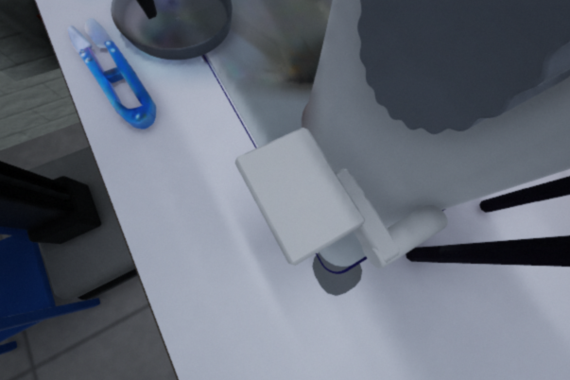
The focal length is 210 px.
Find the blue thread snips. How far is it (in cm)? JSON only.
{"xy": [109, 77], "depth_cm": 16.4}
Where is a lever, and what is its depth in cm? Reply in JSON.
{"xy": [312, 220], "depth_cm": 7.8}
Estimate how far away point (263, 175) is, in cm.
8.2
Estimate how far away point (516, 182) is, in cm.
6.0
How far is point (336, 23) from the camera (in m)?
0.091
